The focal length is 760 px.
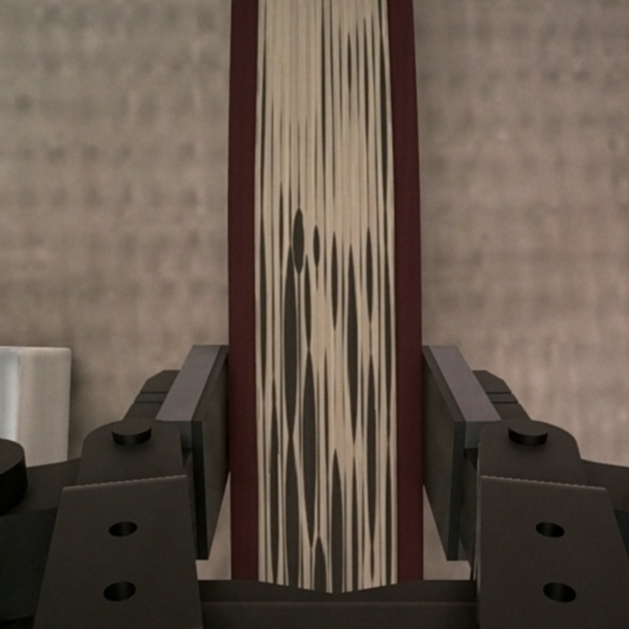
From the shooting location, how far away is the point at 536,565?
0.062 meters

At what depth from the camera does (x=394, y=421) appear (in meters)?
0.133

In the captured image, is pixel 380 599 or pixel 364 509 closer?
pixel 380 599

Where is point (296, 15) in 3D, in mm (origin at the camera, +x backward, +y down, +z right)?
(-132, -52, -3)

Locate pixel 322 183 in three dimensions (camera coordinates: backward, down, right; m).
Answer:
(-0.132, -0.023, 0.001)

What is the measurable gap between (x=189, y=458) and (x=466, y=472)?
1.49 inches

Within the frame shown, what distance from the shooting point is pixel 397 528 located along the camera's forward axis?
0.133m

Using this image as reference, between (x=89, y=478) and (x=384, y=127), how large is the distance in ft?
0.260

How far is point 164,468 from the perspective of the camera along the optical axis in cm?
8.9

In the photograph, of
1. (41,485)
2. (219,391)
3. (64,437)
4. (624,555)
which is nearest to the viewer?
(624,555)

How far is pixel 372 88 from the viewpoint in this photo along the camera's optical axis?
13.3 centimetres

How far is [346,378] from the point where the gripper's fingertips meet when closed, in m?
0.008

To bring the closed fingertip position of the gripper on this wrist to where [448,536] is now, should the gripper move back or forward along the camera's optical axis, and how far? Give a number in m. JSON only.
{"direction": "back", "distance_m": 0.028}

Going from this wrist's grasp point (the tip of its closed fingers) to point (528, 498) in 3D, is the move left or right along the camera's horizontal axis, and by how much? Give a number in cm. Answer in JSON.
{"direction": "right", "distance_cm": 1.9}

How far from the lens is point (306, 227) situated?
0.434 feet

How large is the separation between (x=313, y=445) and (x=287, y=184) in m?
0.046

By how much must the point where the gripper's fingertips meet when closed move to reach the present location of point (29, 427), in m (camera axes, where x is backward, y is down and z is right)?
(-0.020, 0.007, -0.061)

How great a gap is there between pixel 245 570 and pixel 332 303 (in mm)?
49

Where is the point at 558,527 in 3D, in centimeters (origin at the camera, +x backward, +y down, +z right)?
(-6.8, 1.9, 2.2)

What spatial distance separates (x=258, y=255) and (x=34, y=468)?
52mm

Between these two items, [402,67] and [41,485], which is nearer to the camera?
[41,485]

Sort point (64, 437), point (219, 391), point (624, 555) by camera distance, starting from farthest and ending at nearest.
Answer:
1. point (64, 437)
2. point (219, 391)
3. point (624, 555)

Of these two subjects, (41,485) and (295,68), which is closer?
(41,485)

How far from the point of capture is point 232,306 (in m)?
0.131

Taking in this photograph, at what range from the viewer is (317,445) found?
13.2cm

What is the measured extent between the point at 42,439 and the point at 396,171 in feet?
0.315

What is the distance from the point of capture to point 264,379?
0.132m
